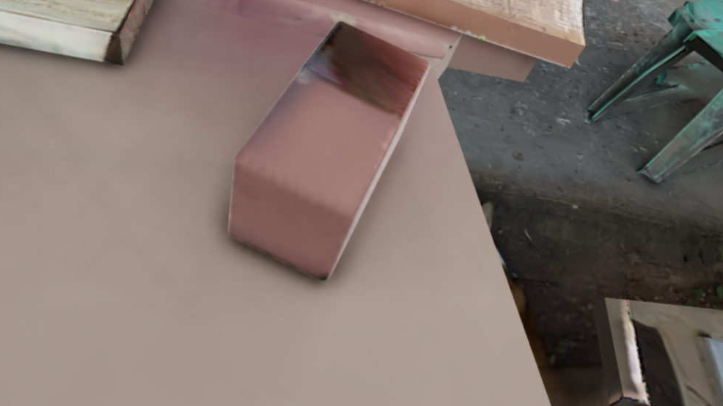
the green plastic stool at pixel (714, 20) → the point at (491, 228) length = 878 mm.
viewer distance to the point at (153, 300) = 195 mm.
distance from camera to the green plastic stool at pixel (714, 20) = 1510 mm.
